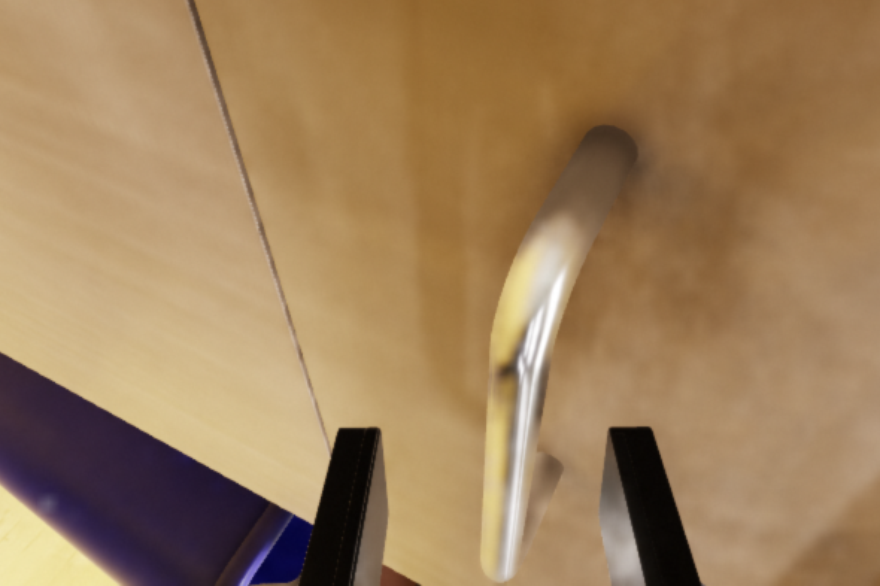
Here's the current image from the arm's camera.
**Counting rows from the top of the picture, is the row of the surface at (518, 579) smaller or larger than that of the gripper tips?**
larger

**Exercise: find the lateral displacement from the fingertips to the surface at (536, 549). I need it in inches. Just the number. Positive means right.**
0.6

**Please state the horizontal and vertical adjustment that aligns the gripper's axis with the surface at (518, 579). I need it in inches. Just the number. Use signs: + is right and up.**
0.4, -5.0

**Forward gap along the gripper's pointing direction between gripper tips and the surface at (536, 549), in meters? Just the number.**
0.058

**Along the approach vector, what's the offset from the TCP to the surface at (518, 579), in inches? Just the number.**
2.8

